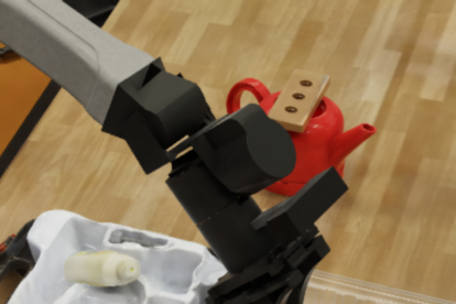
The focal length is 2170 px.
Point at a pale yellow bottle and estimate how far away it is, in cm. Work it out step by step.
Pixel: (80, 266)
Endpoints: (63, 268), (140, 268)
Size in pixels = 140 − 63 = 77 px
Real size ≈ 7.8 cm
Distance from the camera = focal length × real size / size in pixels = 2170 × 7.8 / 77 = 219.8 cm
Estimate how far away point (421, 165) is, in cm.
239.7
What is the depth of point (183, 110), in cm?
193.9
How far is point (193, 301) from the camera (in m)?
2.090
